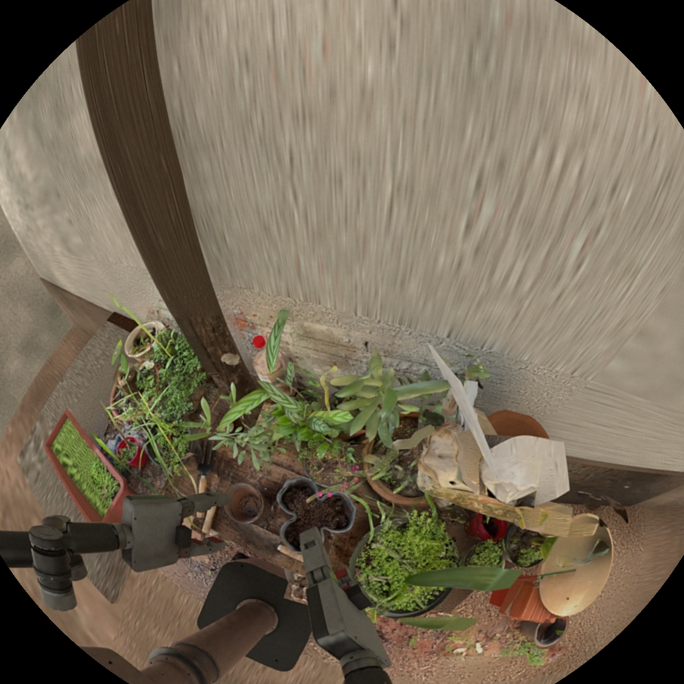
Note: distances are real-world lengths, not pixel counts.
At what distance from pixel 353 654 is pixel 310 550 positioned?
20.8cm

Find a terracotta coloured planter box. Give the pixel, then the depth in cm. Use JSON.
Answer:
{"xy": [101, 486], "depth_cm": 54.1}

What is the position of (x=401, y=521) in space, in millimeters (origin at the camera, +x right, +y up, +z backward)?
(146, -439, -569)

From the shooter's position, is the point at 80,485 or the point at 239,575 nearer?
the point at 80,485

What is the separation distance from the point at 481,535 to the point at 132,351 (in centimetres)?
136.5

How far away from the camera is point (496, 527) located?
547 millimetres

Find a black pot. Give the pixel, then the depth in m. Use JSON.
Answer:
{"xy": [185, 453], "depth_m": 0.646}

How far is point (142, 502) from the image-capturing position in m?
0.326

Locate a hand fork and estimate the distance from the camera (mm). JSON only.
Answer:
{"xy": [207, 470], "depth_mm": 717}

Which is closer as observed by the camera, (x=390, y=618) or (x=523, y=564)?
(x=390, y=618)

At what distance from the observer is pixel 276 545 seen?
1.932ft

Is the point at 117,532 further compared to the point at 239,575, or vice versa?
the point at 239,575

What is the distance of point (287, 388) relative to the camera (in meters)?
0.854

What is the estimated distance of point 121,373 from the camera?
0.760m

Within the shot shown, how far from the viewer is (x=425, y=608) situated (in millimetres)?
409

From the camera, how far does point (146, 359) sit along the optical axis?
90.6 centimetres

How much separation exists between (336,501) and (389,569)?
229 mm

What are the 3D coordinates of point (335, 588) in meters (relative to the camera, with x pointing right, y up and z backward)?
(-0.008, -0.331, -0.269)

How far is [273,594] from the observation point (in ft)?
2.681

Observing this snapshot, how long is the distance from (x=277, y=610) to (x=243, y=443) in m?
0.900
